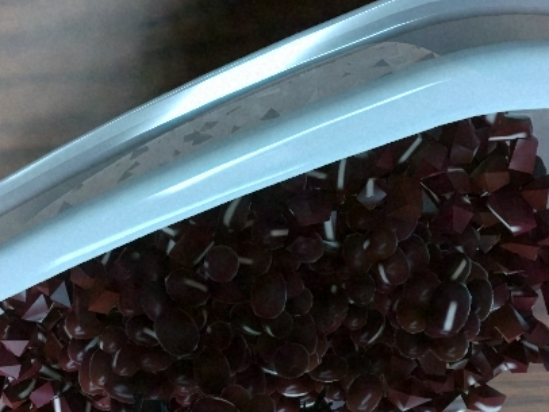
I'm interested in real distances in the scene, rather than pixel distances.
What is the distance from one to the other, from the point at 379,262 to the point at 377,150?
0.021m

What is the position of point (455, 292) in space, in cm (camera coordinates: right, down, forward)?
(3.2, 1.6, 9.9)

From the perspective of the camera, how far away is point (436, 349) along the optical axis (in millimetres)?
103

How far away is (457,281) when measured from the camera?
0.100 metres

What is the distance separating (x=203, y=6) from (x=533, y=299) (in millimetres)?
93

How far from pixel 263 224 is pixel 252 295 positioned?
0.52 inches

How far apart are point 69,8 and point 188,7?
2.6 centimetres

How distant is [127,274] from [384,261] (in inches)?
1.90

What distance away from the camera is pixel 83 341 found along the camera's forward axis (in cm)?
10.7

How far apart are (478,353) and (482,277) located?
24mm

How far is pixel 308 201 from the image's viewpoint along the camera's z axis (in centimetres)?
9.2

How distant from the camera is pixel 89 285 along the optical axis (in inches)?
4.05

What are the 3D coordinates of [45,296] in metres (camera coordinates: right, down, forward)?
(-0.049, 0.020, 0.110)

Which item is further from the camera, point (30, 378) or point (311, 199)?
point (30, 378)

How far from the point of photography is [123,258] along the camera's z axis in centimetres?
9.9

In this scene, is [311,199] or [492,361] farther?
[492,361]

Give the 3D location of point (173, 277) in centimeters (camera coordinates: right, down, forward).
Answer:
(-1.8, 1.3, 9.5)

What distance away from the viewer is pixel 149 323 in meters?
0.101

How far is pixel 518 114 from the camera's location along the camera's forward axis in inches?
3.83

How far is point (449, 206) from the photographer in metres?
0.100
